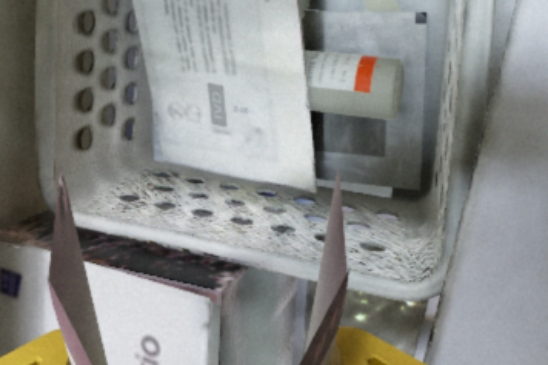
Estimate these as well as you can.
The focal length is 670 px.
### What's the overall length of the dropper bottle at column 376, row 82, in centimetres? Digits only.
3.7

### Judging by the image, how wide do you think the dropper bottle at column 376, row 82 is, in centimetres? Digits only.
2.3

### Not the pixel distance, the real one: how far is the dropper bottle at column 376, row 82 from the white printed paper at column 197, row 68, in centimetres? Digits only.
7.3

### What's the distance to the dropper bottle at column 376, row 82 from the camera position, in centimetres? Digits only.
24.5

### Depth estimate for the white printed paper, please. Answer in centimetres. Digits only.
27.6

